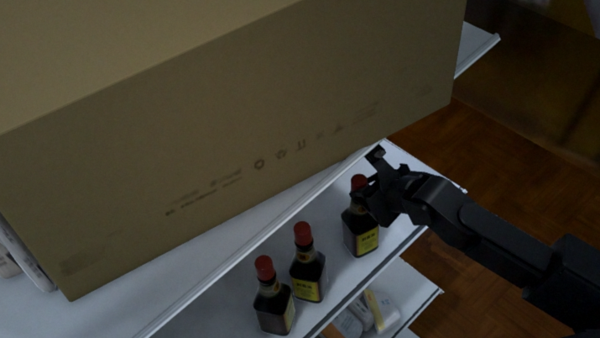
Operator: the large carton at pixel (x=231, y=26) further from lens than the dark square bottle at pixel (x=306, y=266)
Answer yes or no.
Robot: no
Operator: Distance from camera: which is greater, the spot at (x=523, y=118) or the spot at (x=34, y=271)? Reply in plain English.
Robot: The spot at (x=523, y=118) is further.
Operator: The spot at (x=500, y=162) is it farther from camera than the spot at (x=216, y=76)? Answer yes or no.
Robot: yes
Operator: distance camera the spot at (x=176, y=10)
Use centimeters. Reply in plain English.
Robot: Somewhere near 63.3 centimeters.
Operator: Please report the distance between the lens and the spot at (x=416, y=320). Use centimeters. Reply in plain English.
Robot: The depth is 210.0 centimeters.
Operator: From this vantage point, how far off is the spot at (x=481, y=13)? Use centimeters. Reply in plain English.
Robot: I'd estimate 235.4 centimeters.
